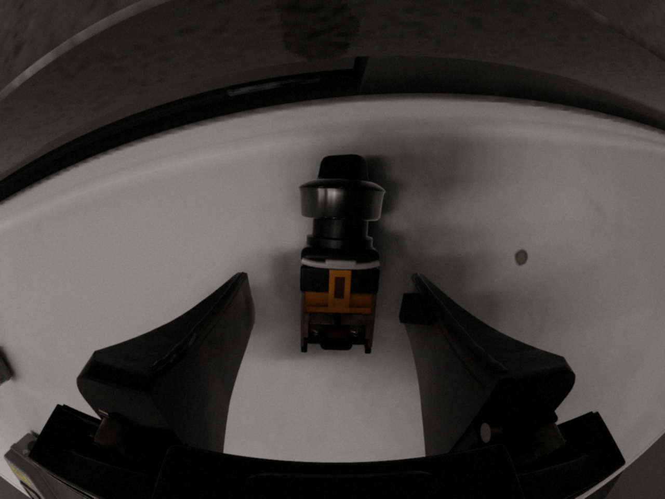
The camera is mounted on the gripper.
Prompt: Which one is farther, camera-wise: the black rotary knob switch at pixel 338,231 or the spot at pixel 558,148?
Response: The spot at pixel 558,148.

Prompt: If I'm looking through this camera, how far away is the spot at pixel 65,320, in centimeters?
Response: Approximately 13.5 centimeters.

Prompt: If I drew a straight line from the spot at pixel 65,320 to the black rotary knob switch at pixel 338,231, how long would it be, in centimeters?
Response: Approximately 19.0 centimeters.

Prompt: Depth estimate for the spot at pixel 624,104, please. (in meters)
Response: Approximately 0.126 meters.

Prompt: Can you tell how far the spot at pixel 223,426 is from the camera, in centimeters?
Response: Approximately 7.7 centimeters.

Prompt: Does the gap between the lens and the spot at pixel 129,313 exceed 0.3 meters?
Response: No.

